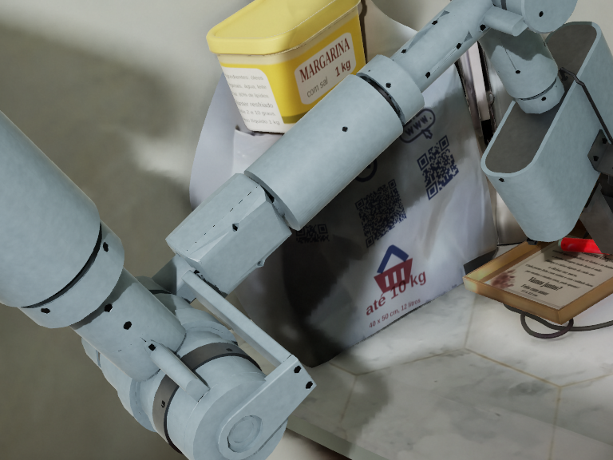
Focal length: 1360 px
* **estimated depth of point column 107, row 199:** 1162 millimeters
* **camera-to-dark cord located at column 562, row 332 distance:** 1143 millimeters
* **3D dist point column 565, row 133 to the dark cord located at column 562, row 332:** 198 millimeters
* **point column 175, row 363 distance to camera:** 758 millimeters
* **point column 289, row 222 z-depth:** 895 millimeters
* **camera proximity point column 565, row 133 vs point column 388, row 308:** Point column 565, row 133
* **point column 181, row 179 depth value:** 1207 millimeters
